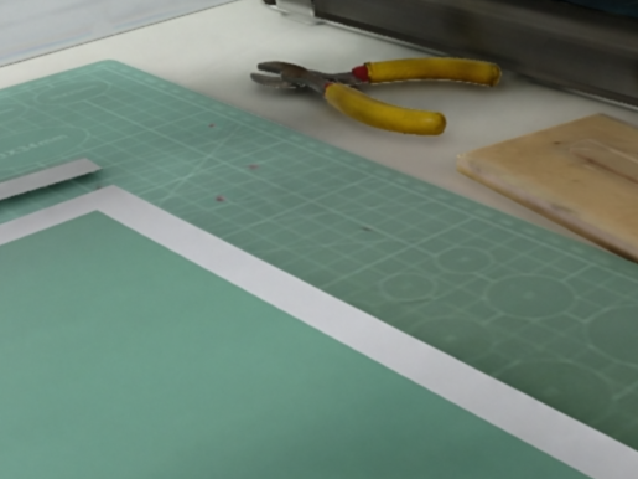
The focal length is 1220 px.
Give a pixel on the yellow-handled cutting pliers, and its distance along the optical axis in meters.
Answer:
(328, 88), 0.516 meters

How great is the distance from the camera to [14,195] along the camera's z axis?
0.440 m

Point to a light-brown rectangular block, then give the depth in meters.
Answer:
(564,165), 0.439 meters

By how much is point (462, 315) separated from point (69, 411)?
0.116 metres

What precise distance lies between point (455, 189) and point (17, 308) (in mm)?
163

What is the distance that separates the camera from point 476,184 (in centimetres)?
44.4

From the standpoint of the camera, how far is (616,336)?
1.121 feet

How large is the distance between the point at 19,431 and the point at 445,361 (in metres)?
0.113

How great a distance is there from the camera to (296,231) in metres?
0.411

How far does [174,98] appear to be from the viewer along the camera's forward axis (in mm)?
532

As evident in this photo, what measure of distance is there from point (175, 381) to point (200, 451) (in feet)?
0.109

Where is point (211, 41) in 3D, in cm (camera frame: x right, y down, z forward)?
(-5.3, -9.7, 60.9)

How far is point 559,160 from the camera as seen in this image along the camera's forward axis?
44.3cm

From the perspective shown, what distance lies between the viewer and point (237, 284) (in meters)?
0.373

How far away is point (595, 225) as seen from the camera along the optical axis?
1.298 ft

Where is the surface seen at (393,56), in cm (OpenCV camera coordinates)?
(3.5, -8.5, 57.8)
